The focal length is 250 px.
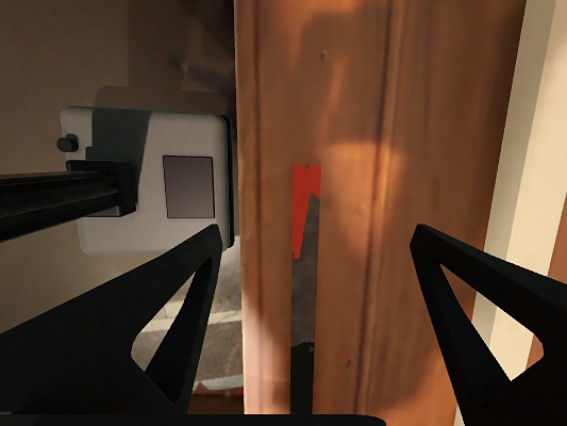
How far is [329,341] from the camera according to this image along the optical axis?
0.713 feet

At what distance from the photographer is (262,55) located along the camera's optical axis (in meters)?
0.17

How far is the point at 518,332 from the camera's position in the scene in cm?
18.3

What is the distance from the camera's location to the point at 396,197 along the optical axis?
18.8 centimetres

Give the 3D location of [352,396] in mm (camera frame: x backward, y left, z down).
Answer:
(-229, -67, 174)

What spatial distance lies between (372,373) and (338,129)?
0.22 meters

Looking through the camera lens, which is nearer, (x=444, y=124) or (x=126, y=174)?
(x=444, y=124)

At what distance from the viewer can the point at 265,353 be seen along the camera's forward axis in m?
0.22

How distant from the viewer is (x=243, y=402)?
1.15 m

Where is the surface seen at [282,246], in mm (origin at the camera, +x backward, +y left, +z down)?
(-201, 0, 27)

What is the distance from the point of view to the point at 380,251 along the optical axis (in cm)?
19.8

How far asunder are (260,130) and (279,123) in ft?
0.05

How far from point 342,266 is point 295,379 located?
0.12 metres

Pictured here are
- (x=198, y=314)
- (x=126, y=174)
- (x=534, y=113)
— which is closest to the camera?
(x=198, y=314)

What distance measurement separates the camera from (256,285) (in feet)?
0.69

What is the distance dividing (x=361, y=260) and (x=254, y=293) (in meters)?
0.09

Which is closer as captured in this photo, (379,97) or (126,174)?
(379,97)

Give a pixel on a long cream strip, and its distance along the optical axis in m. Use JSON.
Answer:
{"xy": [528, 158], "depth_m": 0.156}
